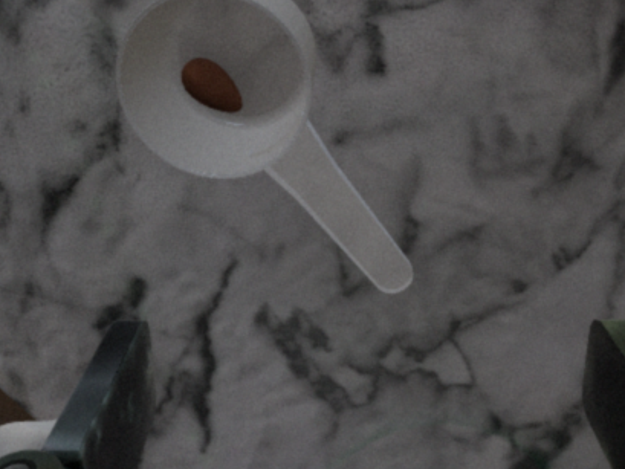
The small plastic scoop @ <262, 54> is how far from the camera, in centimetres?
21.3 centimetres.
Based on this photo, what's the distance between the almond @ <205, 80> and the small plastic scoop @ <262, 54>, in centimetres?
1.9 centimetres.
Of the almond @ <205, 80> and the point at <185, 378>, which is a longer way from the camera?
The point at <185, 378>.
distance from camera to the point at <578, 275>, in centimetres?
23.9 centimetres.
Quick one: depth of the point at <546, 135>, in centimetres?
22.0 centimetres.
